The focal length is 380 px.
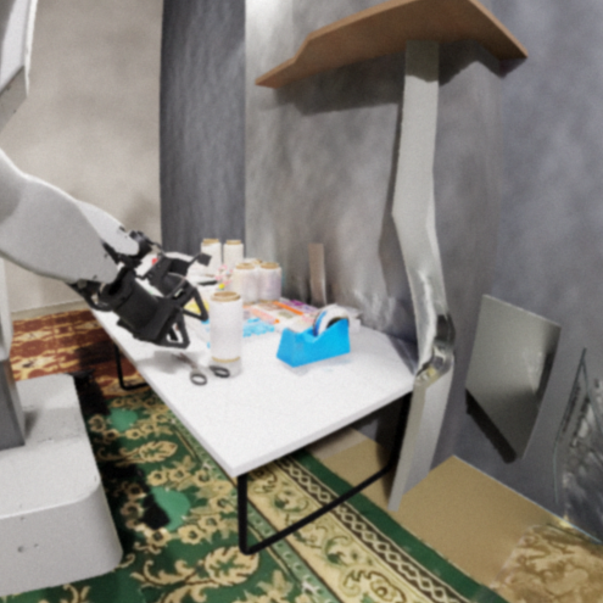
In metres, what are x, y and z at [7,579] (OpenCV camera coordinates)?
(-0.459, 0.439, 0.362)

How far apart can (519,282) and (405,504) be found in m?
0.59

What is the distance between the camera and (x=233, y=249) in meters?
1.50

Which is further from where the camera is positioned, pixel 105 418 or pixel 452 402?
pixel 105 418

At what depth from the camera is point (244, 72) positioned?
1599 mm

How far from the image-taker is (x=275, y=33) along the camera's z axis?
1130 mm

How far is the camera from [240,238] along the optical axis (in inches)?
72.02

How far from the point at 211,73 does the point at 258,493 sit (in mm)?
2051

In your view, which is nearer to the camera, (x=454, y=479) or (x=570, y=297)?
(x=570, y=297)

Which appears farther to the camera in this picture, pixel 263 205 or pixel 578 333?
pixel 263 205

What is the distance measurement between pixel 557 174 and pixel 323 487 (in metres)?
0.91

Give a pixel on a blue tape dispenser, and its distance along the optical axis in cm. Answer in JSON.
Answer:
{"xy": [313, 346], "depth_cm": 77.3}

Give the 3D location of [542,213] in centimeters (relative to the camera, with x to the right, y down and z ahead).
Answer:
(55.2, -20.9, 74.7)

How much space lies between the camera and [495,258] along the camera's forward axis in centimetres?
85.8

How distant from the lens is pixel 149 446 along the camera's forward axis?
956 millimetres

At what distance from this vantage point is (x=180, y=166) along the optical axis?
7.644 feet

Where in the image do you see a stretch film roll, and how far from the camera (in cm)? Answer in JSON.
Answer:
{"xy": [272, 283], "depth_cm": 119.9}

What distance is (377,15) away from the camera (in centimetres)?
62.6

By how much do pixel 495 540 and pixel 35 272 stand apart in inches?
38.69
